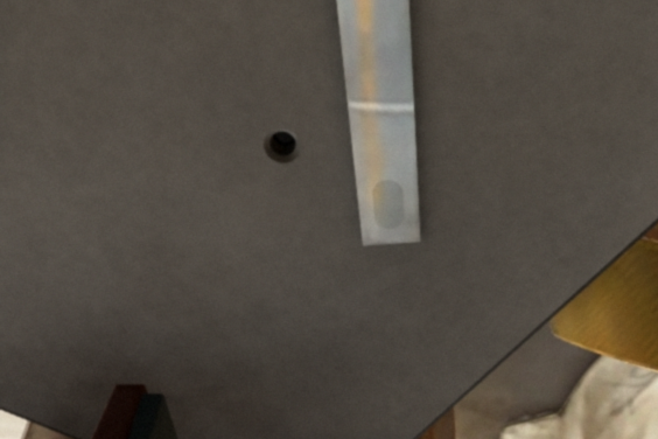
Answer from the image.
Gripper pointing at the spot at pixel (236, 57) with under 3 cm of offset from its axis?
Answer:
no
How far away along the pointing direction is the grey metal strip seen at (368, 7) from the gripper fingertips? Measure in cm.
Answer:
13.2 cm
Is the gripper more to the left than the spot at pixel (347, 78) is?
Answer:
no
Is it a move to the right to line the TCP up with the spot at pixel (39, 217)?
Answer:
no
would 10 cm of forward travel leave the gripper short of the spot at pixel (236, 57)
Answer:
yes
